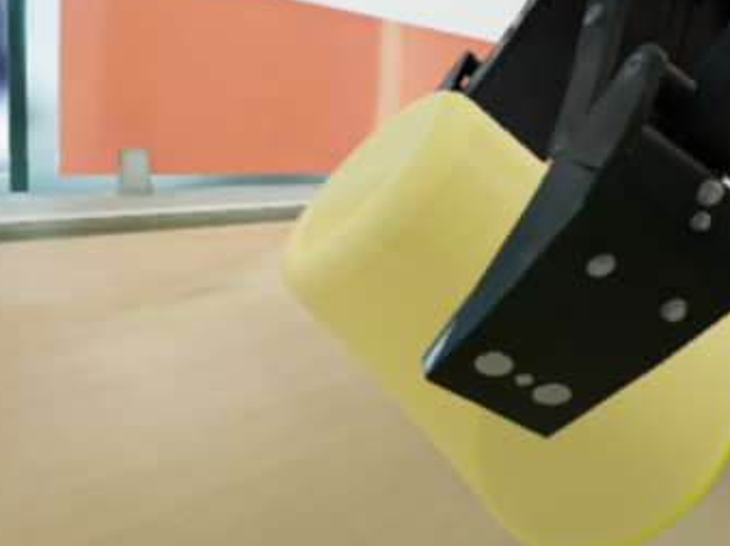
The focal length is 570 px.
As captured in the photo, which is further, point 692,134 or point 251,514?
point 251,514

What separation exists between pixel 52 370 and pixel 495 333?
1.341ft

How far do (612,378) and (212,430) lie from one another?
29.9 centimetres

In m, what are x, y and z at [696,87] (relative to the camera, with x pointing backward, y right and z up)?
(-0.074, 0.046, 0.026)

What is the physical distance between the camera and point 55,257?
69.4cm

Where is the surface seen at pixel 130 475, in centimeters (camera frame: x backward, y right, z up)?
(-31.3, -11.5, -9.8)

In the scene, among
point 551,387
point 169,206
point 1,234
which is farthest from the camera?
point 169,206

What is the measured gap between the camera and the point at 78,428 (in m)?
0.353

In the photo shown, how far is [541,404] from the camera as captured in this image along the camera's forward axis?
0.323 ft

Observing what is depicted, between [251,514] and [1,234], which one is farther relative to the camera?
[1,234]

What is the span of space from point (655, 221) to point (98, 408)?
36.9 centimetres

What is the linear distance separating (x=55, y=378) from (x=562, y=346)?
40.0cm

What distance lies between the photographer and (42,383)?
1.320 ft

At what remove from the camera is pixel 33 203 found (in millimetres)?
775

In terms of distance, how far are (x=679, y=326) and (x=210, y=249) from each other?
72.9cm

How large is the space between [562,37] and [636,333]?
7.9 cm

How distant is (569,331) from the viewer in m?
0.087

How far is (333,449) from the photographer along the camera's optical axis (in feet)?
1.114

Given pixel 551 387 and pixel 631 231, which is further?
pixel 551 387

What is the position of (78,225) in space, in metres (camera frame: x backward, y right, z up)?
(-0.815, -0.392, 0.072)

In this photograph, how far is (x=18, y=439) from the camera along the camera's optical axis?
341 millimetres

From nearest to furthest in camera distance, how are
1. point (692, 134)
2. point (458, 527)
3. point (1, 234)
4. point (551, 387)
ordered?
point (692, 134)
point (551, 387)
point (458, 527)
point (1, 234)

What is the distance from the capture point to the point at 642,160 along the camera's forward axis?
0.072 metres
